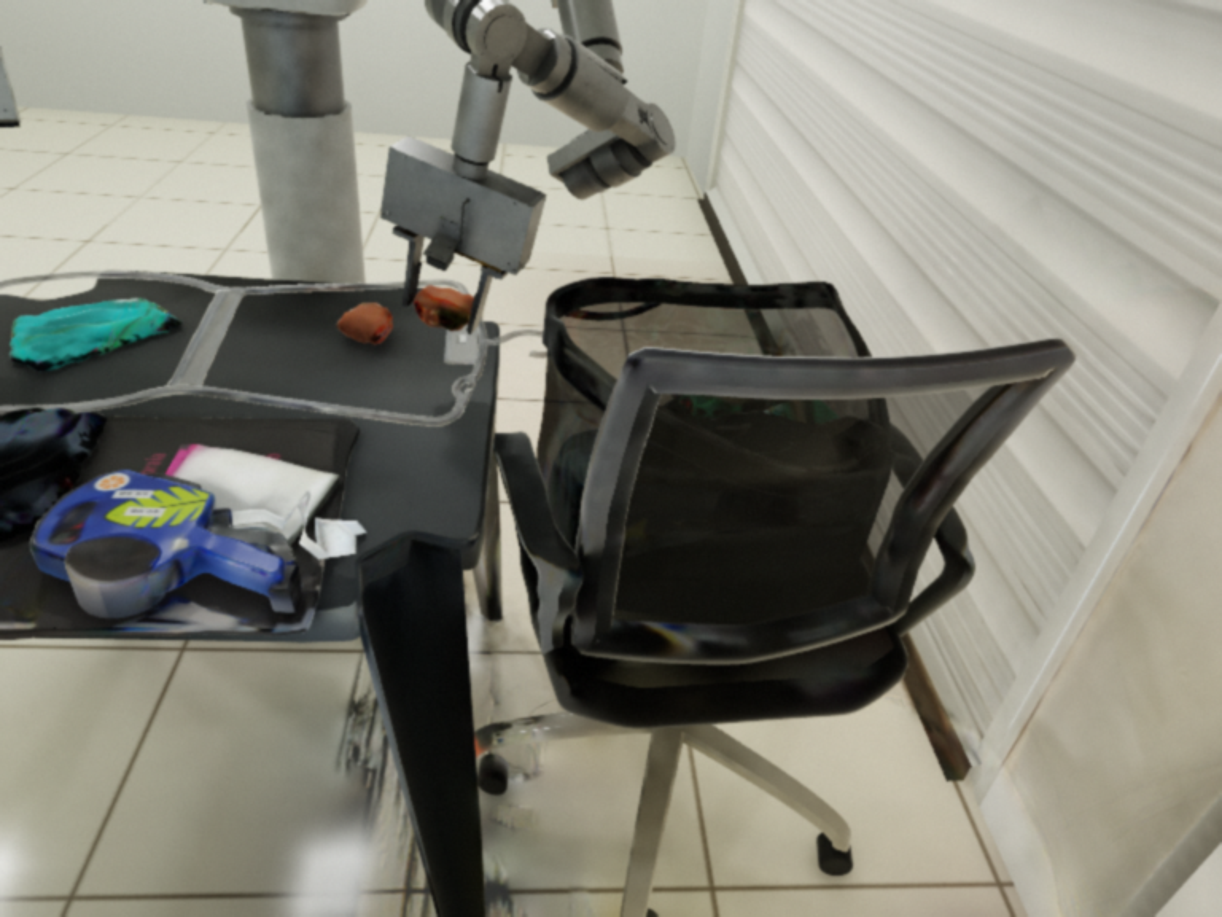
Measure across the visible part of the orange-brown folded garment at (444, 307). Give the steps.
Physical size ≈ 6.9 cm
Edge pixels: (413, 301), (469, 313)
Size in the image = √((469 - 413)² + (313 - 301)²) = 57 px
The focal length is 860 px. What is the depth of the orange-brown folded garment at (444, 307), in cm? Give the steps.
Distance = focal length × physical size / size in the image = 860 × 6.9 / 57 = 104.1 cm
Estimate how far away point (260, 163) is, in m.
1.35
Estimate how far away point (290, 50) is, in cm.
125.0
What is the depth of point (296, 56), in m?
1.26
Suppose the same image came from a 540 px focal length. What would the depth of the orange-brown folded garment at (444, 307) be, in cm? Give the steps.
Distance = focal length × physical size / size in the image = 540 × 6.9 / 57 = 65.4 cm
